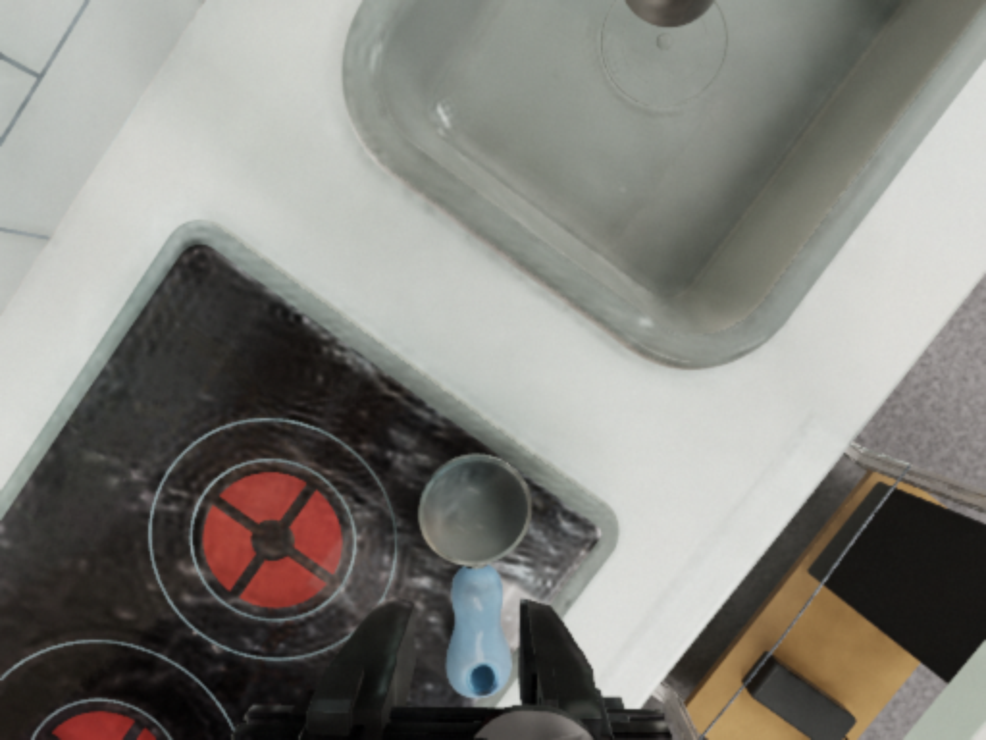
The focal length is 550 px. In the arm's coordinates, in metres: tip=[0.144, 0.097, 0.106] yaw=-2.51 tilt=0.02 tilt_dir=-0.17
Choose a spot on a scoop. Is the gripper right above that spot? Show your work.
Scoop: at (476, 523)
Spot straight below the gripper: (468, 615)
Gap right in the picture ~ 0.002 m
Gap up in the picture ~ 0.025 m
Picture right, in the arm's axes = (cos(yaw), sin(yaw)) = (cos(-2.51), sin(-2.51)) = (-0.807, -0.590)
Picture up, in the arm's axes = (-sin(yaw), cos(yaw)) = (0.590, -0.807)
Move = gap right * picture right + gap up * picture up = 0.002 * (-0.807, -0.590) + 0.025 * (0.590, -0.807) = (0.013, -0.021) m
Goal = tip + move = (0.144, 0.097) + (0.013, -0.021) = (0.157, 0.076) m
Distance to move = sqrt(0.013**2 + (-0.021)**2) = 0.025 m
Lined up (within 0.02 m)? 0.025 >= 0.02, so no
